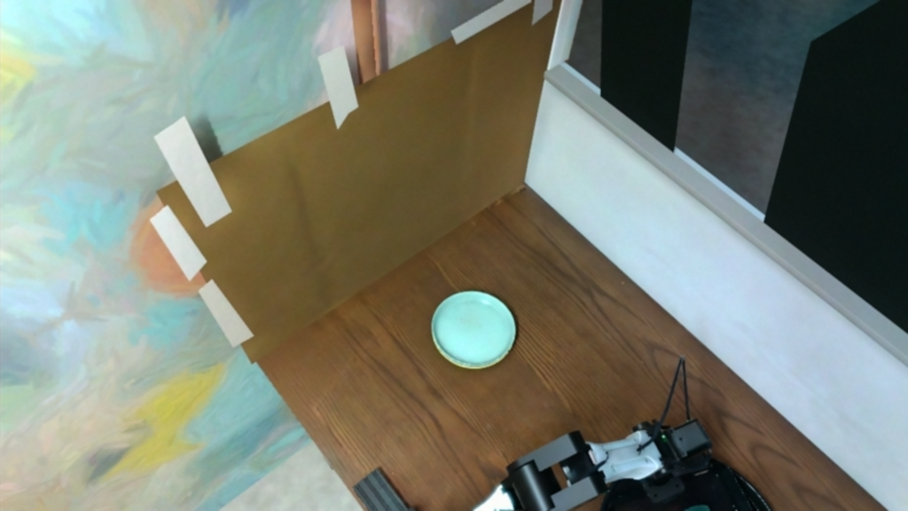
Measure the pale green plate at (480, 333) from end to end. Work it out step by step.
Real size ~ 18.5 cm
Opposite edges: (432, 328), (515, 328)
Size in the image = 515 - 432 = 83 px
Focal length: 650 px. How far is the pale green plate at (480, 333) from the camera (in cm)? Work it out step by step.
Distance from the camera = focal length * real size / size in the image = 650 * 18.5 / 83 = 144.9 cm
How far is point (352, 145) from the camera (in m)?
1.13
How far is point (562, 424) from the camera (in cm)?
136.7
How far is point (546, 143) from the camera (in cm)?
154.6
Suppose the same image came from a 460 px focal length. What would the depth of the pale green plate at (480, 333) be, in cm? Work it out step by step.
Distance from the camera = focal length * real size / size in the image = 460 * 18.5 / 83 = 102.5 cm
